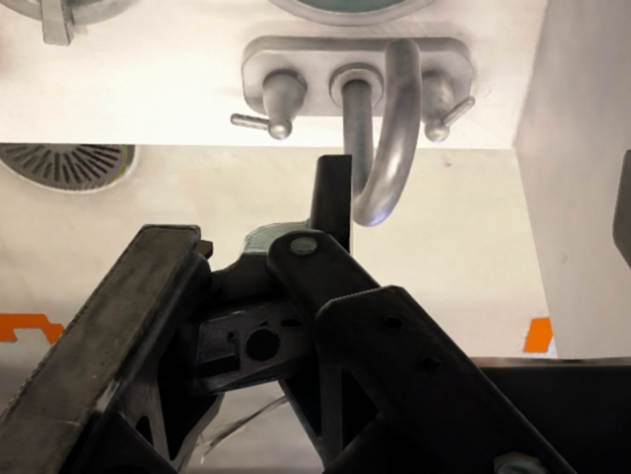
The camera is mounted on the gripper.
(1) Say whether the faucet handle @ column 290, row 87 sits closer to the lens than the faucet spout @ column 377, row 185 does. (Y/N)
Solution: N
(2) Say whether the surface at column 404, row 80 sits closer to the lens than the surface at column 423, row 351 does. (Y/N)
Solution: N
(3) Say whether the surface at column 240, row 3 sits closer to the lens than the surface at column 208, row 381 does. (Y/N)
Solution: N
